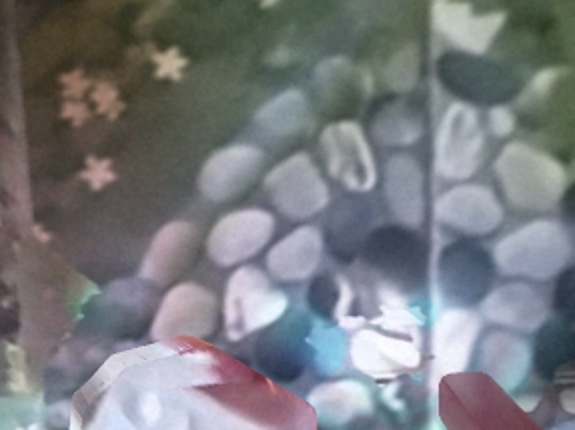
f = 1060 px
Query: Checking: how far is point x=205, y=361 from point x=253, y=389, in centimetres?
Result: 3.3
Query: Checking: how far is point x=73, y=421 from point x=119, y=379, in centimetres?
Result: 6.3
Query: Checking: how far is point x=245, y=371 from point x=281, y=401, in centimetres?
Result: 2.9
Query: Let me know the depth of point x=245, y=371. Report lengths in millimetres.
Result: 628
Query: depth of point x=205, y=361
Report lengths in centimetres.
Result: 62.1
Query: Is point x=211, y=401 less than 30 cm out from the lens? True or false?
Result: False
